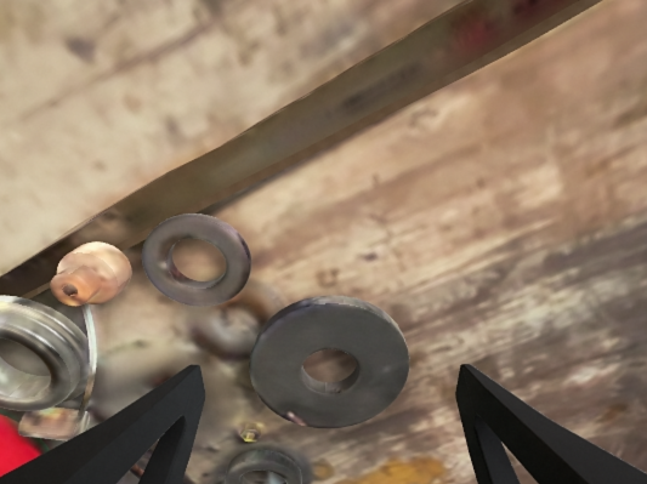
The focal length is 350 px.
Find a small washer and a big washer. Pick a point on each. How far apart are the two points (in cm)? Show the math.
Small washer: pixel (230, 238), depth ≈ 9.9 cm
Big washer: pixel (285, 334), depth ≈ 11.1 cm
Offset in the image plane ≈ 3.4 cm
Depth offset = 11.1 - 9.9 = 1.2 cm
Straight-line distance = √(offset in the image plane² + depth offset²) = √(3.4² + 1.2²) = 3.6 cm
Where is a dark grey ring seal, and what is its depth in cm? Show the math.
Position in the image: (248, 461)
Opposite edges: (228, 467), (297, 467)
Size in pixels = 297 - 228 = 69 px
Real size ≈ 2.7 cm
Distance from the camera = focal length · real size / size in pixels = 350 · 2.7 / 69 = 13.7 cm
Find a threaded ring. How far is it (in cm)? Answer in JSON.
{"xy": [66, 356], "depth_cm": 11.1}
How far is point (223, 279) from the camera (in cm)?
10.4
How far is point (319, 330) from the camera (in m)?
0.11
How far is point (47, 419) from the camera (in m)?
0.12
